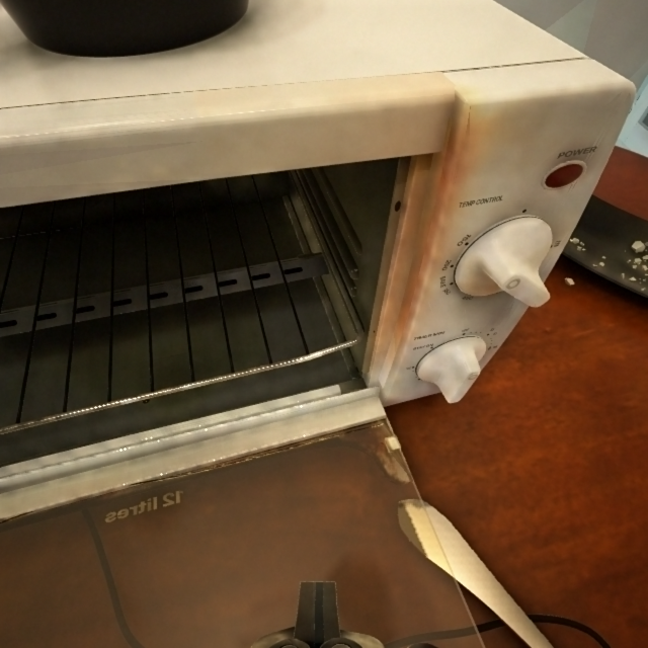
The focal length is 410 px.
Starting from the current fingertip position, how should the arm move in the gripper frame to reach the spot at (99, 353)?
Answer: left 14.3 cm; up 9.6 cm; forward 10.8 cm
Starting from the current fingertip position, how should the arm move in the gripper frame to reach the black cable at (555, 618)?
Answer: right 11.7 cm; down 3.8 cm; forward 6.6 cm
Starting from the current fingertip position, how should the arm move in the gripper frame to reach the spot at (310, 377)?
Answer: left 0.7 cm; up 8.1 cm; forward 10.3 cm
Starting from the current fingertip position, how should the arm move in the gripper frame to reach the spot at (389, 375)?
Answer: right 3.8 cm; up 8.2 cm; forward 7.4 cm
